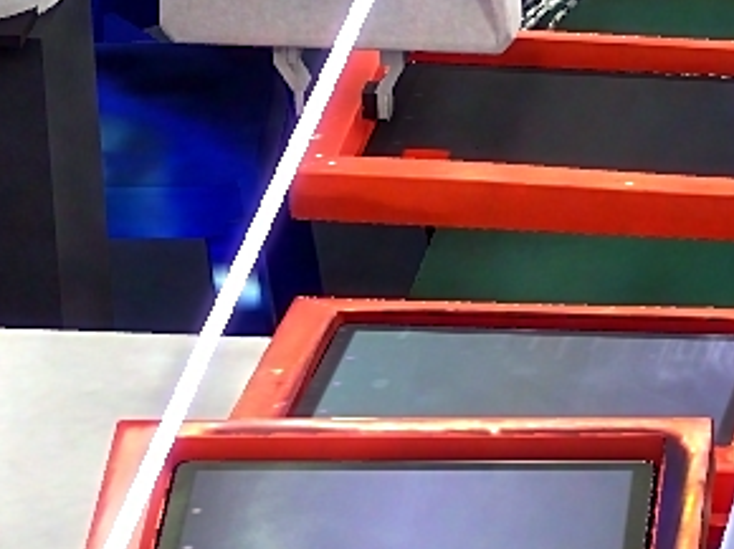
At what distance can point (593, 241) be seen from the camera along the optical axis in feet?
12.71

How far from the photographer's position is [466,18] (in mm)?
3528

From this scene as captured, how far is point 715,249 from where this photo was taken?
151.84 inches

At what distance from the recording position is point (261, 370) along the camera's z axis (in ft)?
11.18

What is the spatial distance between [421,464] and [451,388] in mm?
228

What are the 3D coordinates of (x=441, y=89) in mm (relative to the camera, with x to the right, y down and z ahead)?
(42, -105, 3616)

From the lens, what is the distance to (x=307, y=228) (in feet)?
16.36

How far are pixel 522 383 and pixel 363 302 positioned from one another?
5.21 inches

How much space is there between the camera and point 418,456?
3176 millimetres

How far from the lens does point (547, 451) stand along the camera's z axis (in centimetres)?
316.7

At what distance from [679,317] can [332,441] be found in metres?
0.33

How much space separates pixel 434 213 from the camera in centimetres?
348.6

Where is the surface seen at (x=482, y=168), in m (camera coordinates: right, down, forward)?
(0.063, -0.058, 3.485)

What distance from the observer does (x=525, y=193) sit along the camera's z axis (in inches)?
136.61

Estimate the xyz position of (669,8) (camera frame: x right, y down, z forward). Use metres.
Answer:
(0.199, -0.175, 4.196)
